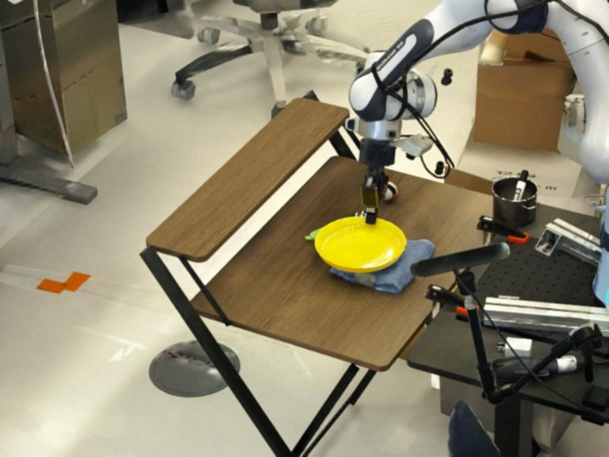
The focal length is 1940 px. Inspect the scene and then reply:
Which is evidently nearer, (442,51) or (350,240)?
(442,51)

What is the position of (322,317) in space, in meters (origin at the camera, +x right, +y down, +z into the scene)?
(0.035, 0.176, 3.826)

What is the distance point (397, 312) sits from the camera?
3.833 meters

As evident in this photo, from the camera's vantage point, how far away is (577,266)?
152.01 inches

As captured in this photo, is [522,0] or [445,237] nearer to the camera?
[522,0]

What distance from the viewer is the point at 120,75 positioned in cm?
575.5

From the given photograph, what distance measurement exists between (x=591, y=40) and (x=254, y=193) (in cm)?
83.6

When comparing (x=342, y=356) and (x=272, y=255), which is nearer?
(x=342, y=356)

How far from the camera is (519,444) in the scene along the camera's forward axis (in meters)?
4.014

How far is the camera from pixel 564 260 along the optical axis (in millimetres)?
3880

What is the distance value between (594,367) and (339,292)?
0.562 meters

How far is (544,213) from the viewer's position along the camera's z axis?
4044mm

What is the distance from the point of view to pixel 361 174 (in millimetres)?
4250

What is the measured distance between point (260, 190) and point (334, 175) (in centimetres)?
32.0

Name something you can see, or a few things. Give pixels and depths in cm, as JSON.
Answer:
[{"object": "yellow plate", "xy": [352, 240], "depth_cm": 394.8}]

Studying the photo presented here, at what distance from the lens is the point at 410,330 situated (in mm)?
3782

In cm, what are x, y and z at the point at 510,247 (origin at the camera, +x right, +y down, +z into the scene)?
(41.7, 3.8, 392.6)

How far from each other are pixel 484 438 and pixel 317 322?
102.0cm
